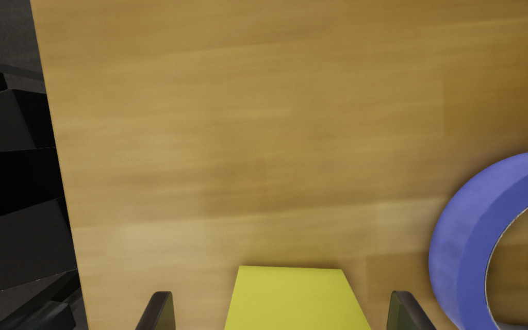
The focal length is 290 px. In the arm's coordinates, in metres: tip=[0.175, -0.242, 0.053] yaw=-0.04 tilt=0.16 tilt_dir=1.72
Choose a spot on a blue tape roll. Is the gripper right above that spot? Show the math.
Blue tape roll: at (450, 256)
Going straight down, the gripper lands at: (278, 261)
Offset right in the image ≈ 0.075 m
Offset up in the image ≈ 0.012 m
Image right, in the arm's axes = (cos(yaw), sin(yaw)) = (cos(-0.04), sin(-0.04)) = (0.999, -0.040)
Image up, in the arm's axes = (-sin(yaw), cos(yaw)) = (0.040, 0.999)
Move = offset right × image right + offset up × image up = 0.075 × (0.999, -0.040) + 0.012 × (0.040, 0.999) = (0.075, 0.009) m
New position = tip + move = (0.175, -0.242) + (0.075, 0.009) = (0.250, -0.233) m
Length of the move = √(0.075² + 0.009²) = 0.076 m
Lined up (within 0.02 m)? 0.076 ≥ 0.02, so no
